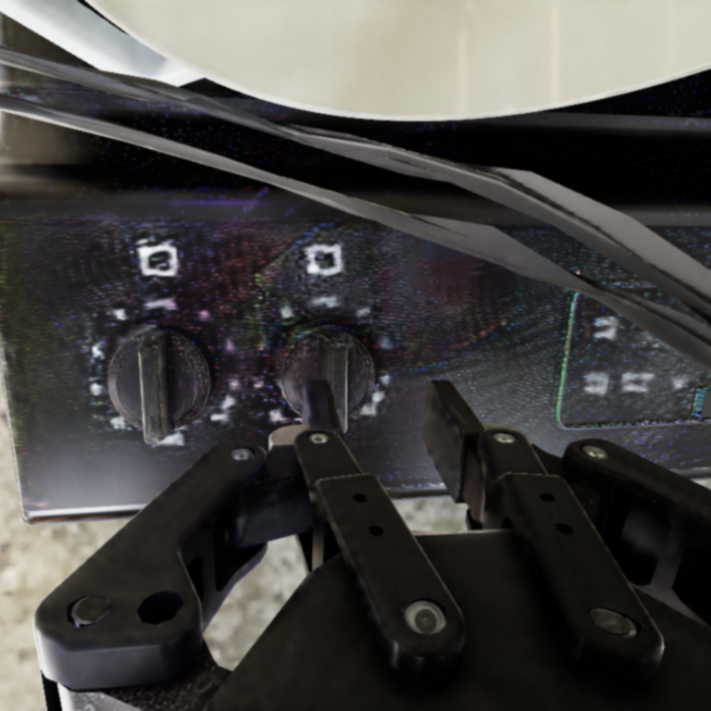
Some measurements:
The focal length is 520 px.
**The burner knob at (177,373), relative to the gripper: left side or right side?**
Left

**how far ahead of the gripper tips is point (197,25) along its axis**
Roughly 4.1 centimeters

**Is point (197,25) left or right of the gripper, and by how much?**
Left 5.6 centimeters

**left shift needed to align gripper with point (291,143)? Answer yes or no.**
Yes

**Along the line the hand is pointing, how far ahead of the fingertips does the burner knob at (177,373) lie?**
Roughly 5.0 centimeters

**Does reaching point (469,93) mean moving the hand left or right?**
Right

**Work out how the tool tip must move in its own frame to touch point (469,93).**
Right 4.7 centimeters; up 10.1 centimeters; forward 7.4 centimeters

